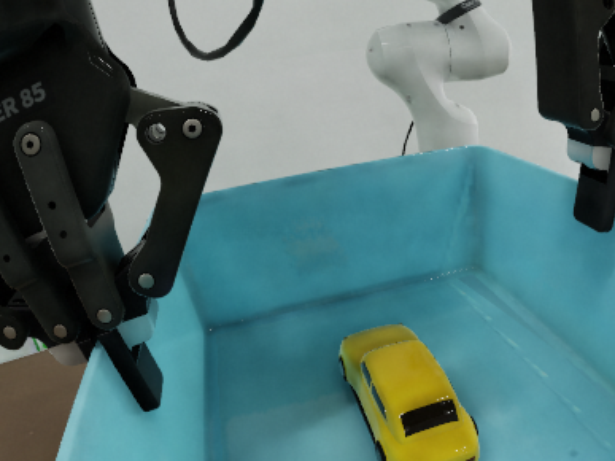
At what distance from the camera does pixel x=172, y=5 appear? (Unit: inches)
10.2
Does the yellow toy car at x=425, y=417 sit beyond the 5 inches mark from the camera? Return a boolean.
True
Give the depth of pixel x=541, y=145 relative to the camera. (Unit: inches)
60.1
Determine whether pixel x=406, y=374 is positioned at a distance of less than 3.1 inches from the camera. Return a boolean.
False
